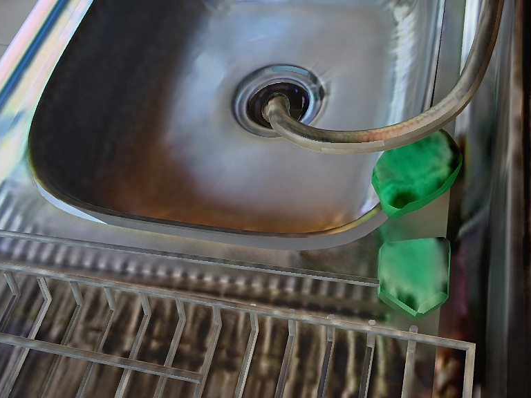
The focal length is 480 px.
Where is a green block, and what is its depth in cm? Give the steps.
Position in the image: (406, 281)
Edge pixels: (414, 239), (414, 320)
Size in the image = 320 - 239 = 81 px
Actual size ~ 5.6 cm
Depth = focal length * actual size / size in the image = 480 * 5.6 / 81 = 33.2 cm
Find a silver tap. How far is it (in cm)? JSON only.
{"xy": [449, 108], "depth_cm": 33.1}
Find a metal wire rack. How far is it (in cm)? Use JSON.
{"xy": [411, 336], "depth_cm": 30.0}
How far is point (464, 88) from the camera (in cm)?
33.5
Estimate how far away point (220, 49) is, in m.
0.65
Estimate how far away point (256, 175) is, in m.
0.55
